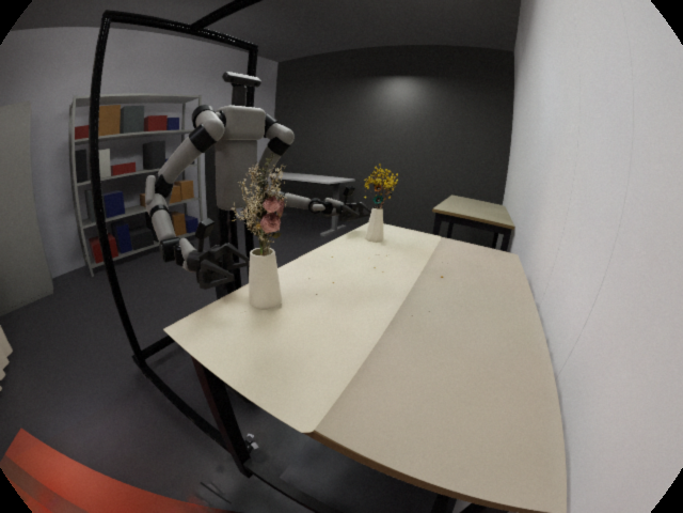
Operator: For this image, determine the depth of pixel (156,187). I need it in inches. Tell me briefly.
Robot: Roughly 29.1 inches.
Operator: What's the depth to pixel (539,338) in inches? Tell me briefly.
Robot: It's 20.8 inches away.
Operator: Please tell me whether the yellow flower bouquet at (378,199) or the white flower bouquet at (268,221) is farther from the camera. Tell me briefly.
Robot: The yellow flower bouquet lies farther out.
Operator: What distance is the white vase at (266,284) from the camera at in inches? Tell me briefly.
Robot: The camera is 23.4 inches from the white vase at (266,284).
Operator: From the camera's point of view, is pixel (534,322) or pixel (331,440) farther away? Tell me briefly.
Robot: Pixel (534,322) is more distant.
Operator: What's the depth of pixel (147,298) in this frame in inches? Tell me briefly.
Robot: Approximately 76.0 inches.
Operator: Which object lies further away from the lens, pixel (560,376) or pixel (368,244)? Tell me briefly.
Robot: Pixel (368,244) is deeper.
